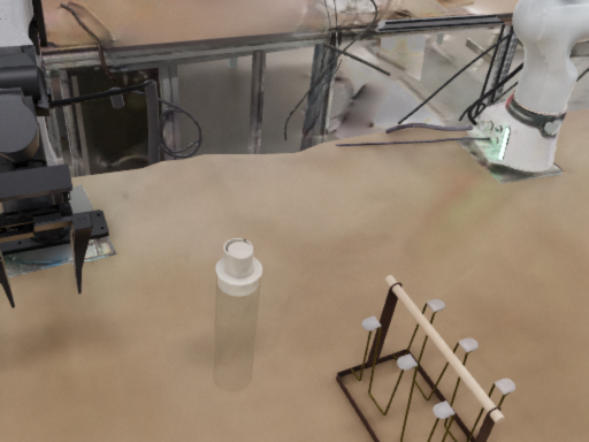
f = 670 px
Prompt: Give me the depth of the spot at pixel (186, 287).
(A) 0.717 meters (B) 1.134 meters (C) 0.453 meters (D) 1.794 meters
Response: B

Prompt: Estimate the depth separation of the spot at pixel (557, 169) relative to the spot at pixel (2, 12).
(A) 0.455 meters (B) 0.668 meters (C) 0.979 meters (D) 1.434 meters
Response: B

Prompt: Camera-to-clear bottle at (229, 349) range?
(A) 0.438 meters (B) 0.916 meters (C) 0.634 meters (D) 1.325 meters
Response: B

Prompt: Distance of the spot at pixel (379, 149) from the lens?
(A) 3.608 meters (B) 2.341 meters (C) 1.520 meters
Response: C

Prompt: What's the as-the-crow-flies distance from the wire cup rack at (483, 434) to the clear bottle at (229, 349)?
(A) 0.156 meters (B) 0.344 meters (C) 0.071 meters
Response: B

